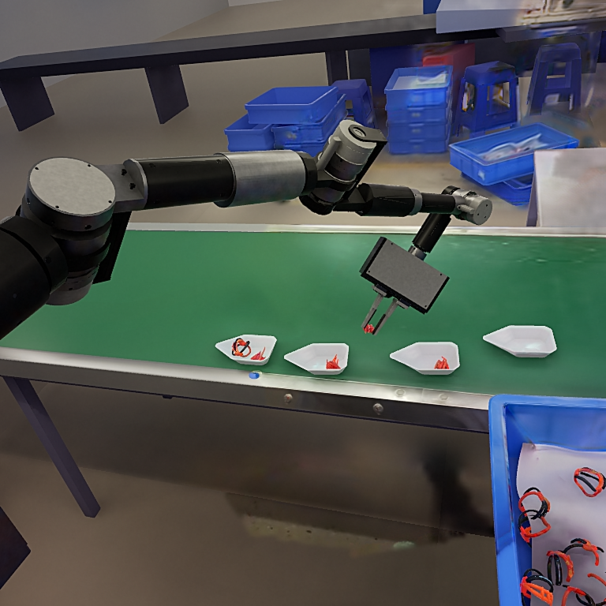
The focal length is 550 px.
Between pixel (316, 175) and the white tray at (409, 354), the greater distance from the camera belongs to the white tray at (409, 354).
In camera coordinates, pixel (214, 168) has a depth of 64 centimeters.
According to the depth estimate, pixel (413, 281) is 108 centimeters from the camera.
